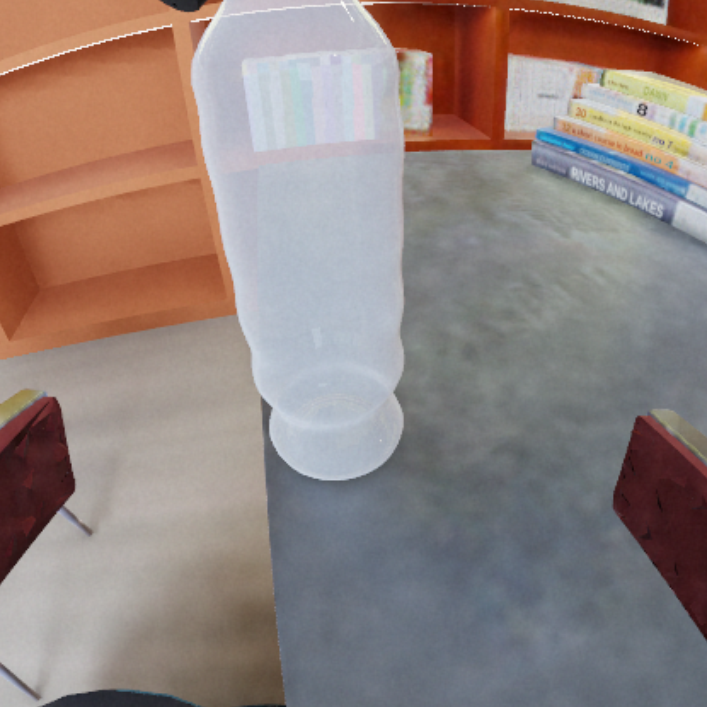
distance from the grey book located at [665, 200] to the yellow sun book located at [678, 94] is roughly 5.1 inches
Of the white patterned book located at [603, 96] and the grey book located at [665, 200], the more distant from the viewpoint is the white patterned book.
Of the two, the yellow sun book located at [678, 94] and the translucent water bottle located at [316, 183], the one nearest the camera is the translucent water bottle.
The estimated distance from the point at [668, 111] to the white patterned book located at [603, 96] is 3.1 inches.
